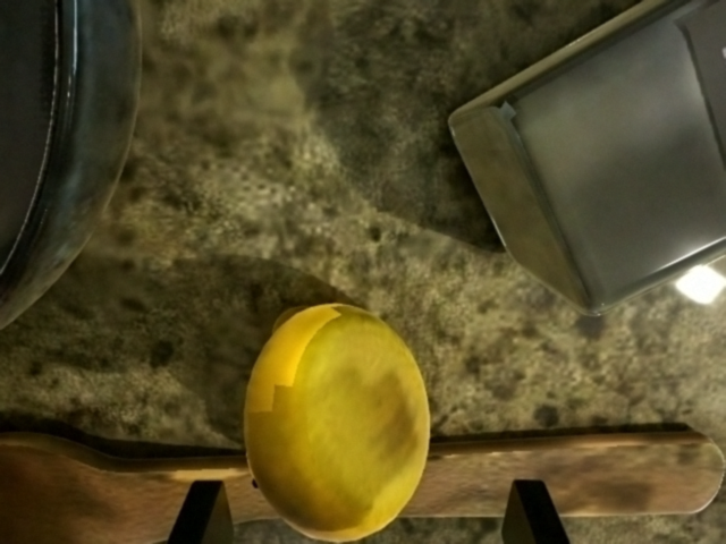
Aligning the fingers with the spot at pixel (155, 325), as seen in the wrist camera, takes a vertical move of 2 cm up.
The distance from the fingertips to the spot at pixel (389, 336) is 4 cm.
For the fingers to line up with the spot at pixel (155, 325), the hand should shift 8 cm left.
